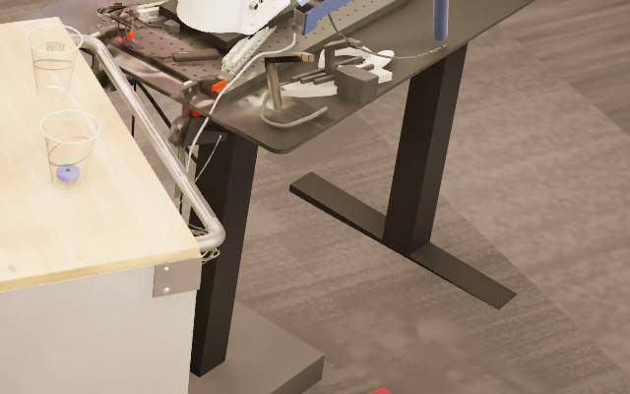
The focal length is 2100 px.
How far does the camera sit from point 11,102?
3506 millimetres

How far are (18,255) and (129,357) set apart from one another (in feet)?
0.864

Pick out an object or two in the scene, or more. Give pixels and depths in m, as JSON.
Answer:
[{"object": "clear cup", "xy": [70, 158], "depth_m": 3.265}]

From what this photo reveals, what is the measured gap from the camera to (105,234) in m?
3.235

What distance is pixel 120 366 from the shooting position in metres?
3.311

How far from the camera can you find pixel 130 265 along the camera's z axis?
3198 mm

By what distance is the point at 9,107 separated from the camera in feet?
11.463

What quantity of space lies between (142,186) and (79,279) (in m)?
0.239

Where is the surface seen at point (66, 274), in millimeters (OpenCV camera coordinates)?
(-373, 116, 3157)

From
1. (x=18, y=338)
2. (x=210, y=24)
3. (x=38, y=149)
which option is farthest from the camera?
(x=210, y=24)

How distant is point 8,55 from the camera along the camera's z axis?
3625 millimetres

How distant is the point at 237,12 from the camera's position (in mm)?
3797

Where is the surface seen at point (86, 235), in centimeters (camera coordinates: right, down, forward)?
(-35.1, 6.0, 322.8)

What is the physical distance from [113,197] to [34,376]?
1.007 ft

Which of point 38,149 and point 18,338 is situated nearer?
point 18,338

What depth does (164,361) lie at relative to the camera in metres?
3.343

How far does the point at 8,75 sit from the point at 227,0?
44.5 cm
